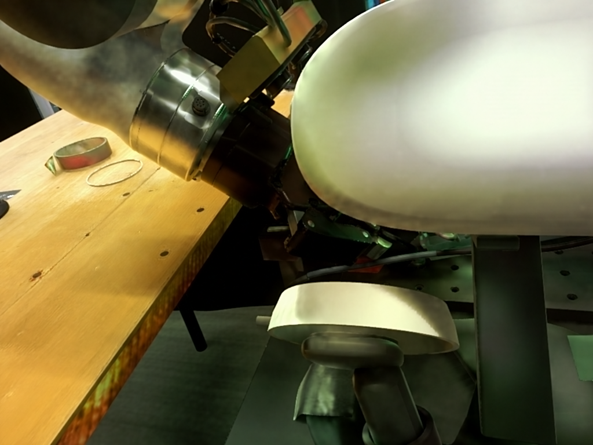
Operator: Checking: how far is the point at [292, 284] from my camera right now?
A) 242 millimeters
B) 370 millimeters
Robot: B
Operator: The white curved band at [423, 323] and the tape roll at [82, 151]: how much farther off is the second one?
A) 311 millimeters
B) 562 millimeters
C) 172 millimeters
Robot: B
Operator: Taking 500 millimeters as the threshold, is the point at [229, 66] beyond it from the camera?
A) Yes
B) No
Robot: B
Operator: I want to know how far the point at [132, 94] is from the camera.
A) 295 millimeters
B) 145 millimeters
Robot: A
